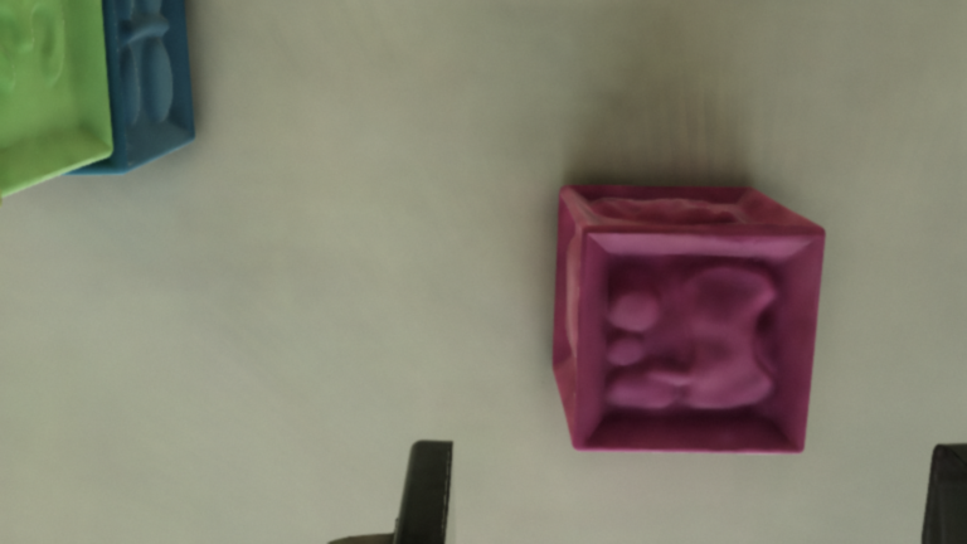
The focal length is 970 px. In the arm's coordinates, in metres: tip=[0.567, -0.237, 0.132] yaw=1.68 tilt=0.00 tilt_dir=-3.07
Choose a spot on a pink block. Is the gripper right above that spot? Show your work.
Pink block: at (671, 306)
Spot straight below the gripper: (634, 361)
Offset right in the picture ~ 0.007 m
Offset up in the picture ~ 0.012 m
Picture right, in the arm's axes = (cos(yaw), sin(yaw)) = (cos(1.68), sin(1.68)) = (-0.109, 0.994)
Picture up, in the arm's axes = (-sin(yaw), cos(yaw)) = (-0.994, -0.109)
Move = offset right * picture right + offset up * picture up = 0.007 * (-0.109, 0.994) + 0.012 * (-0.994, -0.109) = (-0.013, 0.006) m
Goal = tip + move = (0.567, -0.237) + (-0.013, 0.006) = (0.554, -0.231) m
Length of the move = sqrt((-0.013)**2 + 0.006**2) = 0.014 m
Lined up (within 0.02 m)? 0.014 < 0.02, so yes
